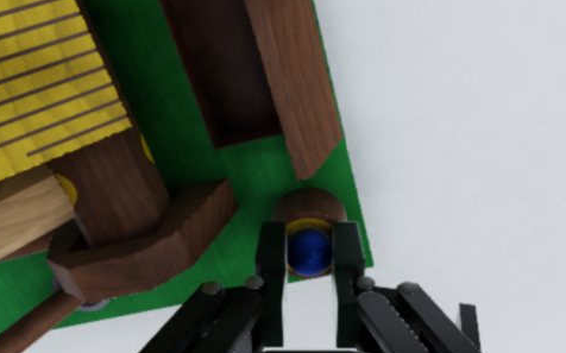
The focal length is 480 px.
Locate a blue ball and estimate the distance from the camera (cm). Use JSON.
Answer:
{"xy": [316, 244], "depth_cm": 13.1}

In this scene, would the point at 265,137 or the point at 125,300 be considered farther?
the point at 125,300

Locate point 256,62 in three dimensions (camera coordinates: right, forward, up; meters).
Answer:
(-0.008, 0.140, 0.033)

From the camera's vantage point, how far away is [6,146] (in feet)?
0.348

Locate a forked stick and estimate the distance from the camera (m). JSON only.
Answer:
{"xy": [58, 307], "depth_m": 0.161}

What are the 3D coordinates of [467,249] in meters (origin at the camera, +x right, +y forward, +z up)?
(0.068, 0.173, -0.027)

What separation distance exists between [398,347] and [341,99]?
0.261ft

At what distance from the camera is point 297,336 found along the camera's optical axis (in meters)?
0.197

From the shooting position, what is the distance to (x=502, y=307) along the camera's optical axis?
18.5 centimetres

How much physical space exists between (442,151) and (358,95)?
1.37 inches

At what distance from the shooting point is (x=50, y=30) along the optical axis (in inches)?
4.09

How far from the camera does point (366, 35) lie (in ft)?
0.459

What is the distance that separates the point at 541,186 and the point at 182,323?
127mm

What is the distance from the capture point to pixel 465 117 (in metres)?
0.150

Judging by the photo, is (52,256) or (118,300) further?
(118,300)

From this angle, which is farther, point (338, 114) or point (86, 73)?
point (338, 114)

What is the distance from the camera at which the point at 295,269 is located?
134mm

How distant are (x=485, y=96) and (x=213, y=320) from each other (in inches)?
4.11

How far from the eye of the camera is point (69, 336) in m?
0.202
